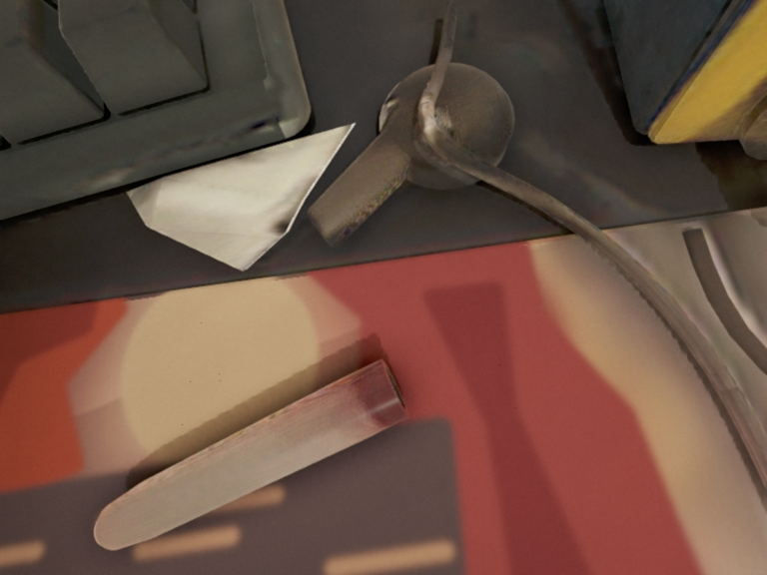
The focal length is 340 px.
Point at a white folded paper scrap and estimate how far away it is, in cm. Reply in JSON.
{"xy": [188, 213], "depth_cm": 6.4}
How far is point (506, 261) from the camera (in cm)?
7.1
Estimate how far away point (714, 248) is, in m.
0.068
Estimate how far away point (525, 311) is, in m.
0.068
